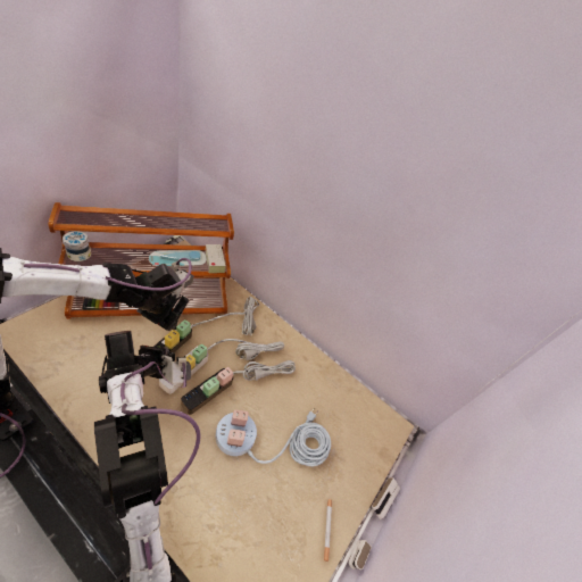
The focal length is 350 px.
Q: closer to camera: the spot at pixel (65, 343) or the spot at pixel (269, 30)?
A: spot at pixel (269, 30)
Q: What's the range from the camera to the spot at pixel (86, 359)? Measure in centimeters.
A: 102.3
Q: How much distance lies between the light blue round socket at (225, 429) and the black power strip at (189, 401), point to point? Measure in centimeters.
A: 12.6
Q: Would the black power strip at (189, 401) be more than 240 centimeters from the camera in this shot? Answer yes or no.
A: No
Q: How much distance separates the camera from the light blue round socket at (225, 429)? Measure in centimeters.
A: 95.7
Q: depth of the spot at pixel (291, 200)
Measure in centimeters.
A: 102.6
